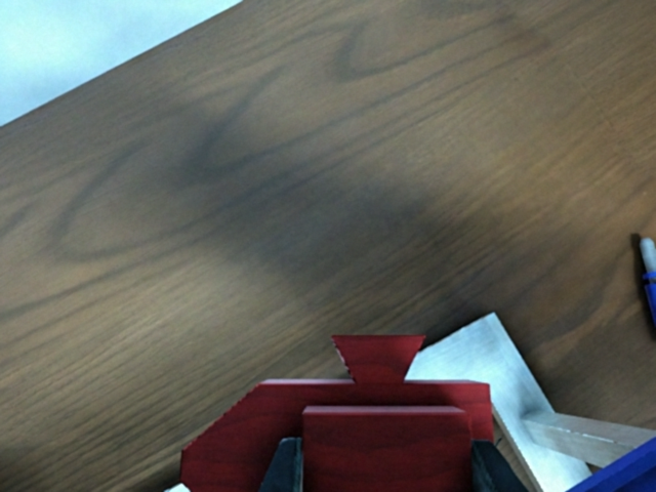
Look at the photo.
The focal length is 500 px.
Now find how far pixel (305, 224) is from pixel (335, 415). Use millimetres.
256 millimetres
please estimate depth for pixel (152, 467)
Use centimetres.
30.9 centimetres
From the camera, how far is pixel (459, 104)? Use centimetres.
36.9 centimetres
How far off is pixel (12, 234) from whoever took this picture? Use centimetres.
34.6 centimetres
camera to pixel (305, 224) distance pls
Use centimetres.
34.7 centimetres
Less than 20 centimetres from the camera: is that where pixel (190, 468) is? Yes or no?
yes
